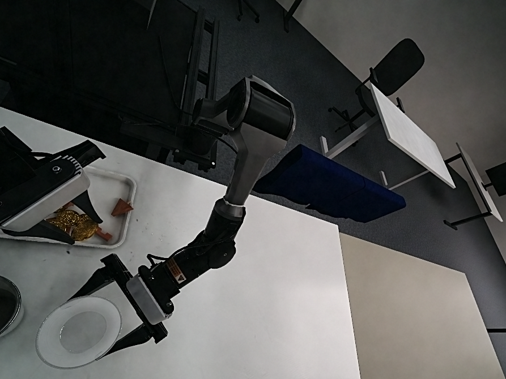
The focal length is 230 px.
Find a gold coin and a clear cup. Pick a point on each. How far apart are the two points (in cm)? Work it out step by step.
Gold coin: pixel (87, 228), depth ≈ 31.3 cm
Clear cup: pixel (97, 327), depth ≈ 41.3 cm
Gap across the image ≈ 19.5 cm
Depth gap = 41.3 − 31.3 = 10.0 cm
Total distance = √(gap across the image² + depth gap²) = √(19.5² + 10.0²) = 21.9 cm
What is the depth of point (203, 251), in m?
0.375
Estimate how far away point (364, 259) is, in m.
1.020
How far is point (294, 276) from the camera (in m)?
0.742
